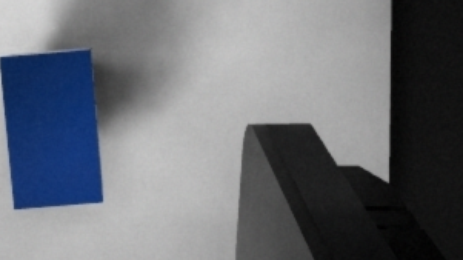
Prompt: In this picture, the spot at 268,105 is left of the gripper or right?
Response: right

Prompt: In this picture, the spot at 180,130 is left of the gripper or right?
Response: right

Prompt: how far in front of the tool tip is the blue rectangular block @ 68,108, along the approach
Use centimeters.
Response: 2.5 centimeters

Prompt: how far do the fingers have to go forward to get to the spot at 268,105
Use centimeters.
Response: 5.0 centimeters

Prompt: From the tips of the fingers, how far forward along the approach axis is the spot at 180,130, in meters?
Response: 0.049 meters

